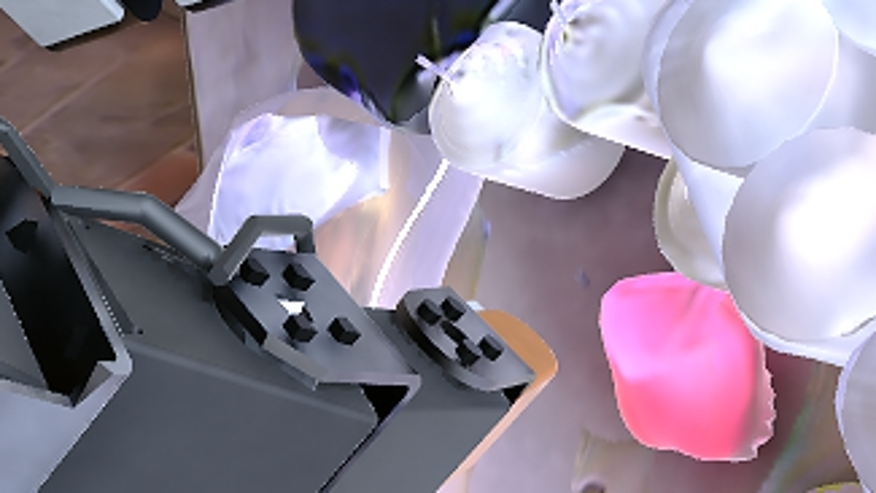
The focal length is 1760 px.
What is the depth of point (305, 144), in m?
0.484
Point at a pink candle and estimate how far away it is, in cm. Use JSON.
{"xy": [685, 332], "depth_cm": 38.9}
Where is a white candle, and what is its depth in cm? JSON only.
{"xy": [570, 162], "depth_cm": 44.1}
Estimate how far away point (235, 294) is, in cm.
21.4
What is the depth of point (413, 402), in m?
0.244
